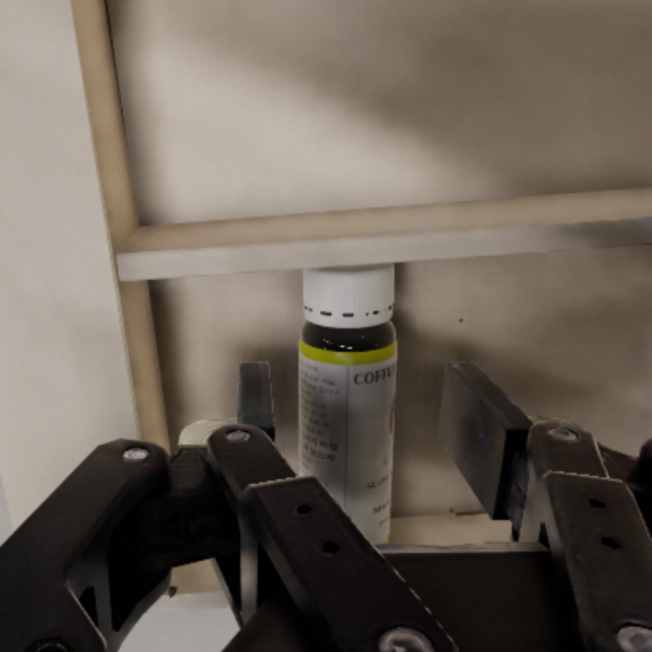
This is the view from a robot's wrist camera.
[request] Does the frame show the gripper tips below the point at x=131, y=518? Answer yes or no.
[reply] no
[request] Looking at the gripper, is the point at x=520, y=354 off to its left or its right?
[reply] right
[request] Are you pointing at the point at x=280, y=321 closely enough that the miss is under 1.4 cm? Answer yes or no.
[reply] no
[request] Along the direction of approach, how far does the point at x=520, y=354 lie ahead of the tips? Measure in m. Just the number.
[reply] 0.010
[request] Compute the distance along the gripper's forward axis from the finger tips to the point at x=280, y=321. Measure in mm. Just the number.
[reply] 11
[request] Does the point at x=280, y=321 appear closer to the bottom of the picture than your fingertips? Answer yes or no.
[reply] no
